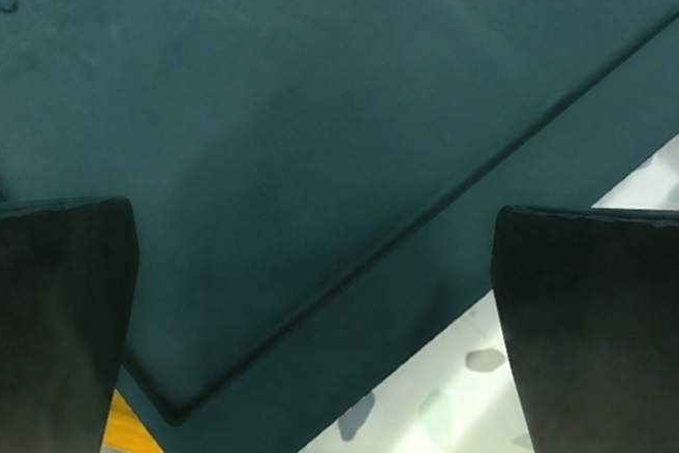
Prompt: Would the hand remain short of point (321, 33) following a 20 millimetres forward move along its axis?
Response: Yes

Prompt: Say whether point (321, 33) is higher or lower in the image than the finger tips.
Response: Higher

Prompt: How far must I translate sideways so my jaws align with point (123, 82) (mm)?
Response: 29 millimetres left

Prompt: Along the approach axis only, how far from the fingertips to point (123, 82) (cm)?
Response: 3.2 centimetres

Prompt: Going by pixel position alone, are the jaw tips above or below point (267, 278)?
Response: Above

